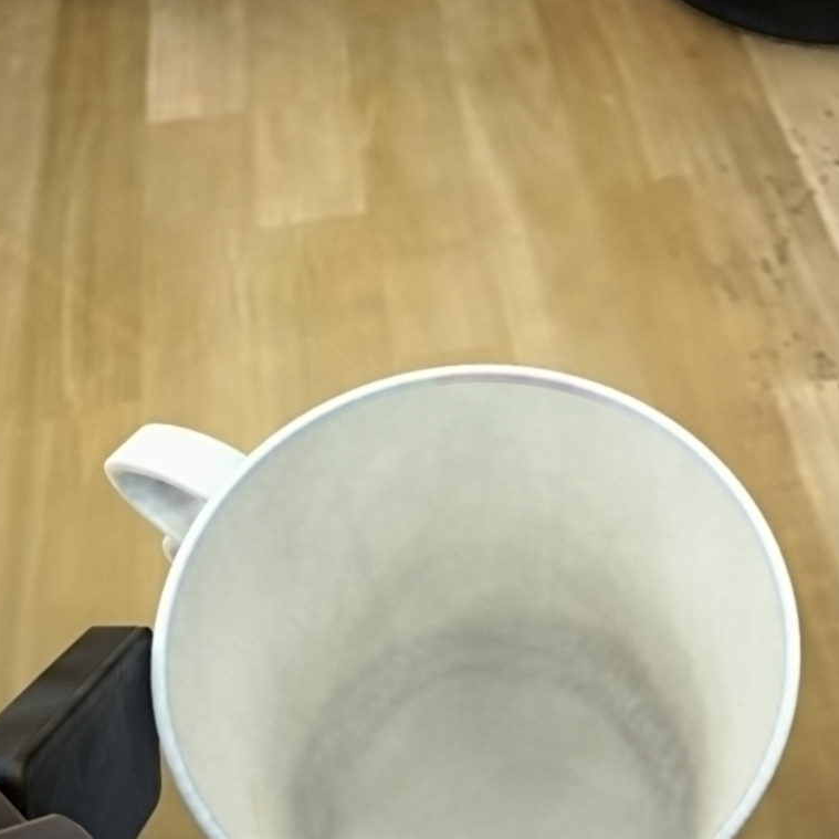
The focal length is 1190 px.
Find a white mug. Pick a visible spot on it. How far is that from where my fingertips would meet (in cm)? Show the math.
Where the fingertips would meet: at (526, 671), depth ≈ 15.2 cm
White mug: at (305, 650), depth ≈ 17.8 cm
Forward = object depth - fingertip depth = 17.8 - 15.2 = 2.6 cm
Right of the fingertips ≈ -3.3 cm
Down from the fingertips ≈ 0.3 cm
Distance = √(forward² + right² + down²) = √(2.6² + (-3.3)² + 0.3²) = 4.2 cm
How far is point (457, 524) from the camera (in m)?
0.180
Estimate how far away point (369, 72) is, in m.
0.323
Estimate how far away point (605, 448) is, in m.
0.159
